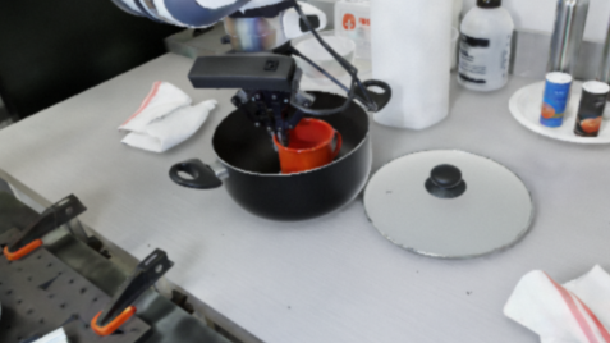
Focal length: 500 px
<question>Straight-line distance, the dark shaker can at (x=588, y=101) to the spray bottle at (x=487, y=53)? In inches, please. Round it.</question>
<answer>9 inches or so.</answer>
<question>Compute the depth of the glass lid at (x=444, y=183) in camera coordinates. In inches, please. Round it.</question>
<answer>It's about 27 inches away.</answer>
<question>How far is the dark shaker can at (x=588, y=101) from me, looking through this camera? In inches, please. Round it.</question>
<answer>Around 31 inches.</answer>
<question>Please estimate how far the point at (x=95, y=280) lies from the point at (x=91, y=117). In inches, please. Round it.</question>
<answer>Approximately 22 inches.</answer>
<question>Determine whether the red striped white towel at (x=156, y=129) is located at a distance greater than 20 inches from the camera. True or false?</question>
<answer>true</answer>
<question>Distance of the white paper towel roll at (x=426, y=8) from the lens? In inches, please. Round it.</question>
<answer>Around 31 inches.</answer>
